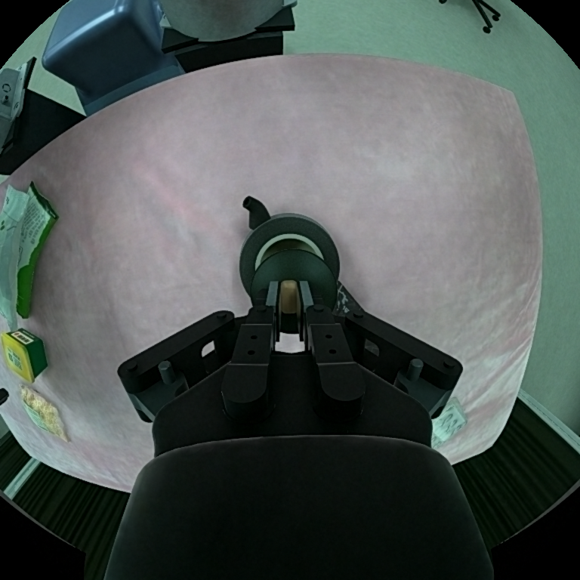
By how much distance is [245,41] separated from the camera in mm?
200

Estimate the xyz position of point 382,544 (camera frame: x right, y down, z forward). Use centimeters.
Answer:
(1.0, 2.7, 1.5)

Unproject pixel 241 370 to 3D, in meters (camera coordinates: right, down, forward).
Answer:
(-0.014, 0.023, 0.068)

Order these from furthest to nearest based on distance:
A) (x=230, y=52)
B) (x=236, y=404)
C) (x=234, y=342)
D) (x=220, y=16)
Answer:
1. (x=230, y=52)
2. (x=220, y=16)
3. (x=234, y=342)
4. (x=236, y=404)

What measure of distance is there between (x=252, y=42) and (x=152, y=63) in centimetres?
27.5

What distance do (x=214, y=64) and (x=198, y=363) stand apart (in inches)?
14.91

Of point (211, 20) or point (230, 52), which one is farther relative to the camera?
point (230, 52)

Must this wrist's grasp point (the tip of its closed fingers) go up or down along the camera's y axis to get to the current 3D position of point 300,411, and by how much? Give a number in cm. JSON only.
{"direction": "down", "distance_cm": 2.7}

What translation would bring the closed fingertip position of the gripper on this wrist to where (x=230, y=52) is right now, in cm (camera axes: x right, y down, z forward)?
(-7.7, -31.8, 6.2)

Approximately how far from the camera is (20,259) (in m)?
0.22

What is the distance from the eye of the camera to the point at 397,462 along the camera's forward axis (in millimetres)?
26

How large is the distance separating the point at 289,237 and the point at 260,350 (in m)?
0.14

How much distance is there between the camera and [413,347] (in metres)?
0.09

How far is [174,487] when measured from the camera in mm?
24

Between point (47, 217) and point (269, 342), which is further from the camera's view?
point (47, 217)

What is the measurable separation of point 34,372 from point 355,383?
49.3cm

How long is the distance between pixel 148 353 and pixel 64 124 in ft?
2.17

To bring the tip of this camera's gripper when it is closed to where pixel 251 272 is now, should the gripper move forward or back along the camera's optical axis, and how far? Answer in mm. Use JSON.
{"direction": "forward", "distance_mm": 52}

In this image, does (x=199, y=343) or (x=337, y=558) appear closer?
(x=337, y=558)

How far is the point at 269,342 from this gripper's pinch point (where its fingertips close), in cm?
7.3

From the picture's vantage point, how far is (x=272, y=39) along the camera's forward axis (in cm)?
20.2

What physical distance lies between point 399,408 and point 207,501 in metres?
0.06

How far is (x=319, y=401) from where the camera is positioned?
64mm

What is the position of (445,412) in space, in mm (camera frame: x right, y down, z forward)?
(245, 193, 309)

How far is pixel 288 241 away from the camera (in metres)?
0.25

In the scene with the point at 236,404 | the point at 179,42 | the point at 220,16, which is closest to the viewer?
the point at 236,404

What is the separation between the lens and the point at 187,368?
0.09 metres
